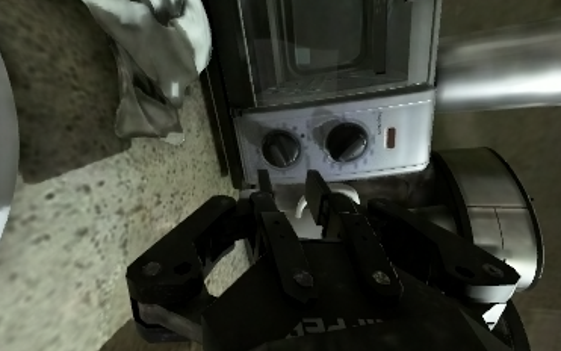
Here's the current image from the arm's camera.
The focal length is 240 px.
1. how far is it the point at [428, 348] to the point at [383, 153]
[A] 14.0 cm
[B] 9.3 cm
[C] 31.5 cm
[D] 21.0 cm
D
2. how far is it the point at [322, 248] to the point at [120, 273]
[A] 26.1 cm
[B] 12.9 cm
B
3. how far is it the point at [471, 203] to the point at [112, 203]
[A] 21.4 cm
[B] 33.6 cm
B
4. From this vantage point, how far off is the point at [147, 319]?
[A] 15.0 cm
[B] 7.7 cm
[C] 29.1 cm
B
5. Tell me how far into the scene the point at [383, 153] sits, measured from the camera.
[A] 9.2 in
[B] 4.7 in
A
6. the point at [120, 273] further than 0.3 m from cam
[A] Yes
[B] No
B
